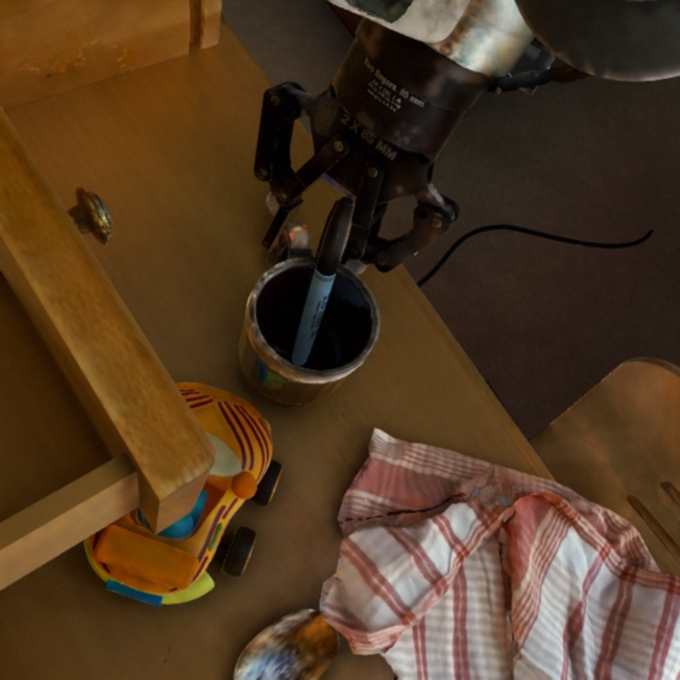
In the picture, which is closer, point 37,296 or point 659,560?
point 37,296

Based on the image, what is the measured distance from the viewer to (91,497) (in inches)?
6.77

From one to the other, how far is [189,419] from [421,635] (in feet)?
0.896

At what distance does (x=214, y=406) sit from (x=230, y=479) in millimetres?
42

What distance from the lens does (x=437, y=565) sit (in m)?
0.391

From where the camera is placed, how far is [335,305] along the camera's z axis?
41.4 centimetres

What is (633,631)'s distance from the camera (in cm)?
41.5

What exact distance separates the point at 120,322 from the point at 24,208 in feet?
0.142

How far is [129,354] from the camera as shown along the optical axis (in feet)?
0.586

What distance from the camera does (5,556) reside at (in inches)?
6.76

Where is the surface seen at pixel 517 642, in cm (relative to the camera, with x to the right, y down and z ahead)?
(10.9, 18.5, 40.4)

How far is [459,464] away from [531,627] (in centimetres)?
10.6

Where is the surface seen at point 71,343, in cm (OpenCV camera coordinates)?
(-7.1, 0.1, 17.5)

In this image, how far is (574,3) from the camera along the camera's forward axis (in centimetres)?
19.5

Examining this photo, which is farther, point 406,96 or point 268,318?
point 268,318

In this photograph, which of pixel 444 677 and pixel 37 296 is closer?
pixel 37 296

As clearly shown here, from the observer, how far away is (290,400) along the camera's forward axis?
39.7cm

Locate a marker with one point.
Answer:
(318, 288)
